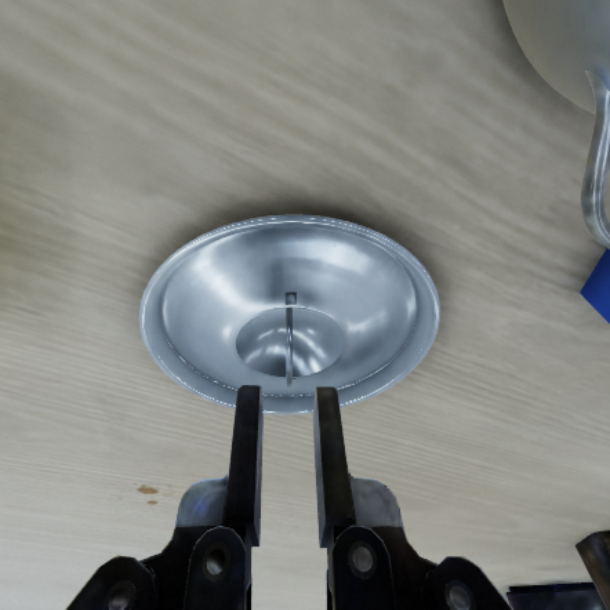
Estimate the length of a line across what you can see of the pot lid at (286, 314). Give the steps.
True size: about 11.6 cm
Edges: (139, 314), (440, 314)
Size in the image = 440 - 139 = 301 px
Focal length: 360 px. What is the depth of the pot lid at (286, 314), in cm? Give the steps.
Distance = focal length * true size / size in the image = 360 * 11.6 / 301 = 13.9 cm
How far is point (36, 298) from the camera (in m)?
0.15
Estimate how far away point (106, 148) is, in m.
0.11
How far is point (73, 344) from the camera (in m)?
0.16
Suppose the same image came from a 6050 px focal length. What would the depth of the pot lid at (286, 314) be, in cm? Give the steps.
Distance = focal length * true size / size in the image = 6050 * 11.6 / 301 = 233.2 cm
